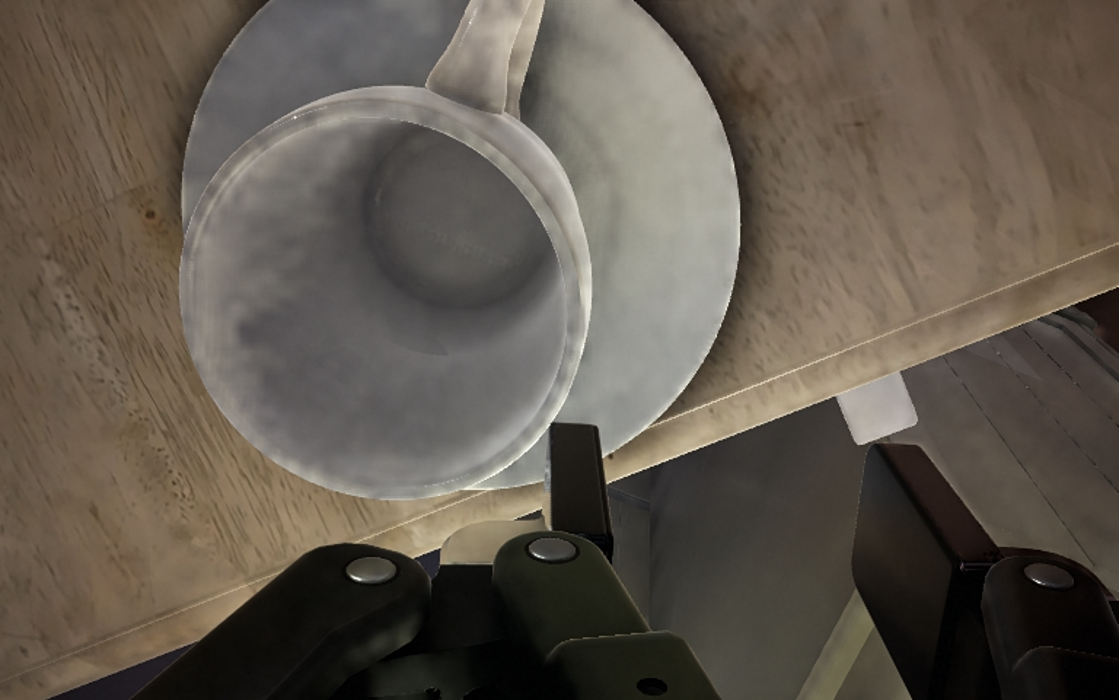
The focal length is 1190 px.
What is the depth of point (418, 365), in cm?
34.8
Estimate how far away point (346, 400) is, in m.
0.320
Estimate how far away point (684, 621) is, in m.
0.818
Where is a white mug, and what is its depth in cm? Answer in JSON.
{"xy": [386, 363], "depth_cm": 34.4}
